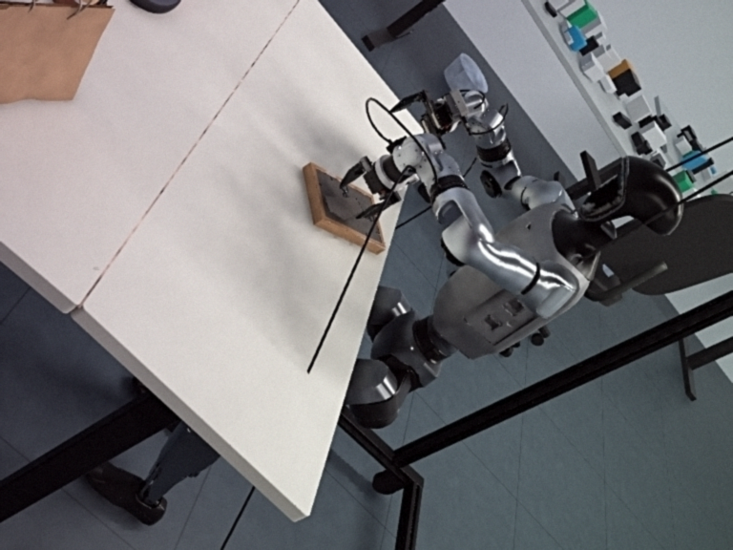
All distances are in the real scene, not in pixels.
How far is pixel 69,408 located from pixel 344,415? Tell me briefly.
Around 0.80 m, point to point.
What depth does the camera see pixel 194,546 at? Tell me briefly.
The depth is 2.14 m.
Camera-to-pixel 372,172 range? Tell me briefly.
Pixel 372,172 sits about 1.57 m away.
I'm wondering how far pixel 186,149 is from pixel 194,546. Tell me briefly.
1.09 m or so.
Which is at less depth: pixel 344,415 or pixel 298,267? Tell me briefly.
The closer one is pixel 298,267.
